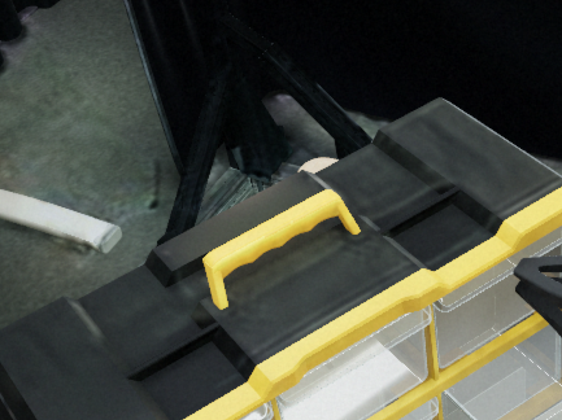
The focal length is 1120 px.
Prompt: distance from camera to point (78, 151)? Report lengths in meters.
Response: I'd estimate 2.5 m.

Prompt: What's the distance from my viewpoint to point (121, 237)? Report lengths in meters.
Response: That's 2.3 m.

Prompt: Is point (140, 366) or point (426, 123) the nearer one?
Response: Point (140, 366) sits closer.

Prompt: With point (356, 261) as zero, what's the depth of point (134, 118)? Report lengths in meters.
Response: By about 1.9 m.

Prompt: what is distance of point (405, 1) to the camera
Report lengths in meters.
Response: It's 2.2 m away.

Prompt: Please determine how far apart point (426, 123) and point (140, 366) are. Report lengths in meters.
Response: Looks like 0.3 m.

